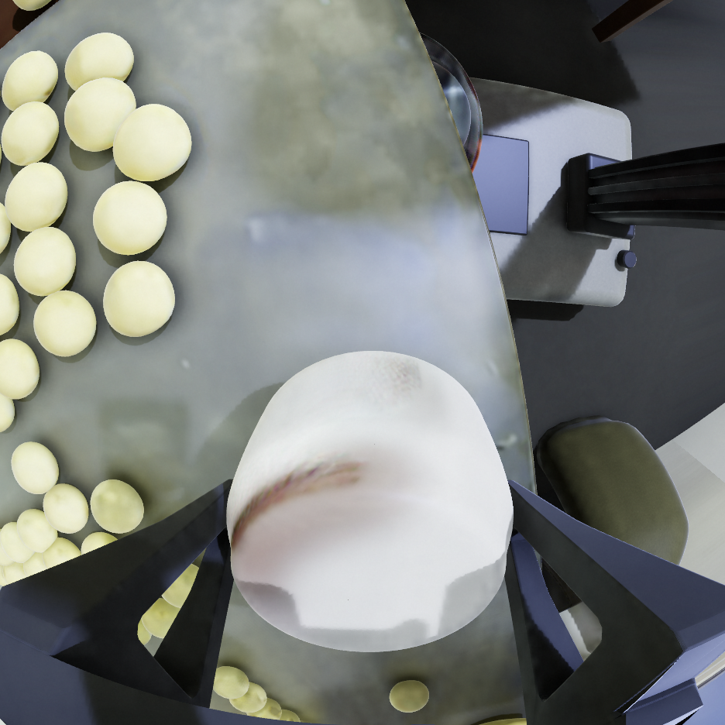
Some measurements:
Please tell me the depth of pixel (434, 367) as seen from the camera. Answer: 11.6 cm.
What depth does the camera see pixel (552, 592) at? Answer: 88.4 cm.
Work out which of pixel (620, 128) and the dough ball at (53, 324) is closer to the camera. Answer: The dough ball at (53, 324).
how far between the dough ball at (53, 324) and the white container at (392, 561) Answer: 17.0 cm.
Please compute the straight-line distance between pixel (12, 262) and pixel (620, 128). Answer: 102.6 cm.
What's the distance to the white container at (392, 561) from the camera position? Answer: 7.5 cm.
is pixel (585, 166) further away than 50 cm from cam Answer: Yep.
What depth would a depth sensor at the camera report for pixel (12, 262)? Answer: 15.7 cm.
